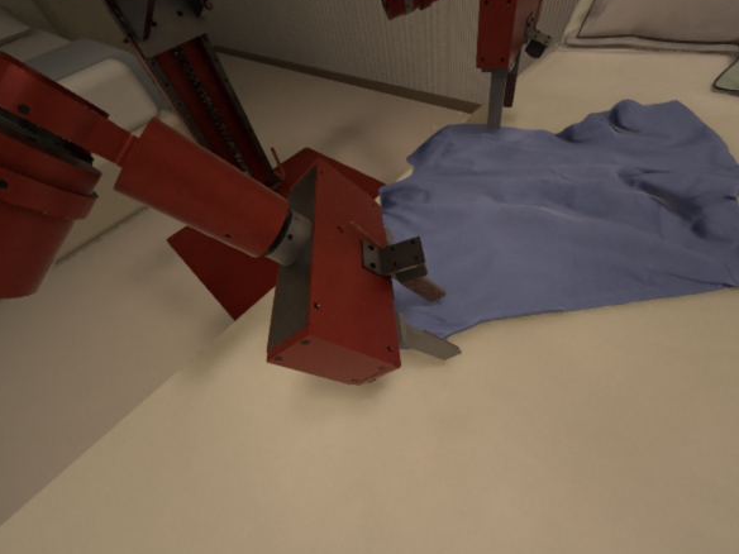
nearer of point (284,335) and point (457,81) = point (284,335)
depth to point (143,208) (cm) = 164
point (435,338) z-depth (cm) = 28
